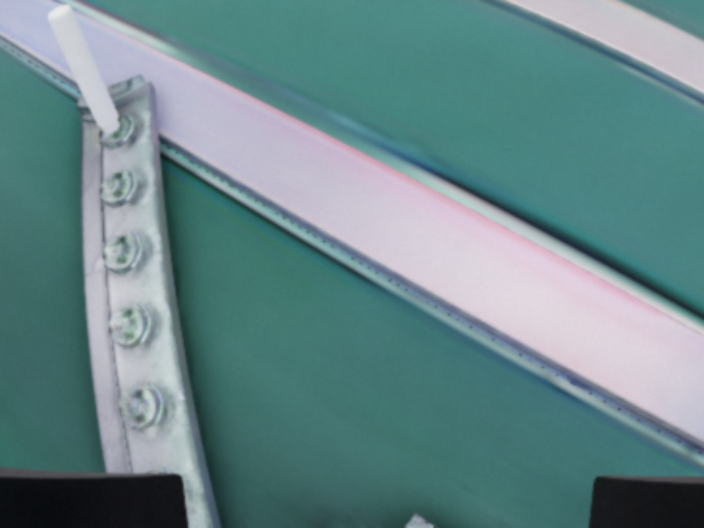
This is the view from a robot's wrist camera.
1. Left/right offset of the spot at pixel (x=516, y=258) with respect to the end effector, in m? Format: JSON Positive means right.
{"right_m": 0.048}
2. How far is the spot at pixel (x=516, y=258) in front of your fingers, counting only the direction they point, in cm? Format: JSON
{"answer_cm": 13.6}
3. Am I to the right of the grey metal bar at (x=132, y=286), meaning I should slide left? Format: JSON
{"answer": true}
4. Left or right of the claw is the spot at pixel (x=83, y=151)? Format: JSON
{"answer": "left"}
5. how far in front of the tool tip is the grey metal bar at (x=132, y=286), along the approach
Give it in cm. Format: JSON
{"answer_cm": 12.2}
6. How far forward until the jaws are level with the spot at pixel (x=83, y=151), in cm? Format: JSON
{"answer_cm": 15.5}
